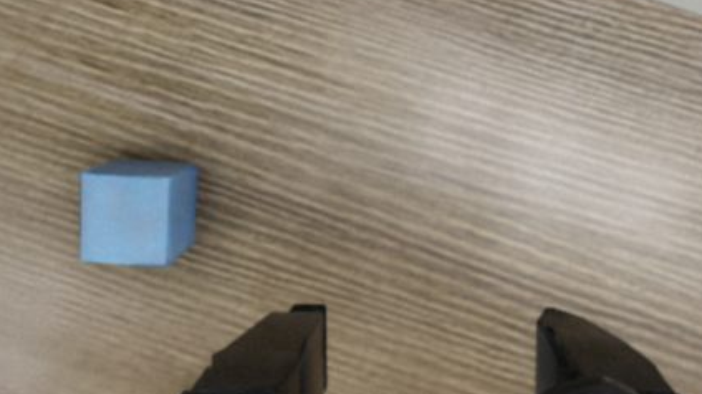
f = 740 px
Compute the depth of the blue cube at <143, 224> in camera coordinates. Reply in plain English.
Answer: The distance from the camera to the blue cube at <143, 224> is 24.0 cm.
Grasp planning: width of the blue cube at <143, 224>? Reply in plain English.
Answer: Measured across, the blue cube at <143, 224> comes to 3.8 cm.
